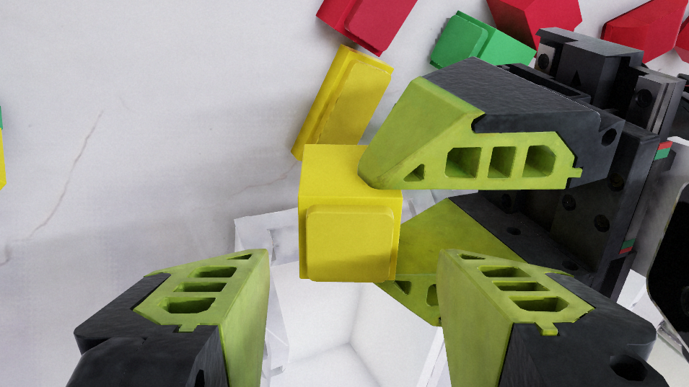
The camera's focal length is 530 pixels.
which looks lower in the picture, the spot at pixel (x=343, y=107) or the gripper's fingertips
In the picture, the gripper's fingertips appear lower than the spot at pixel (x=343, y=107).
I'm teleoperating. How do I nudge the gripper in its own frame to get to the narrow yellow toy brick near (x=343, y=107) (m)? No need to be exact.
0.00 m left, 0.00 m up and 0.13 m forward, gripper frame.
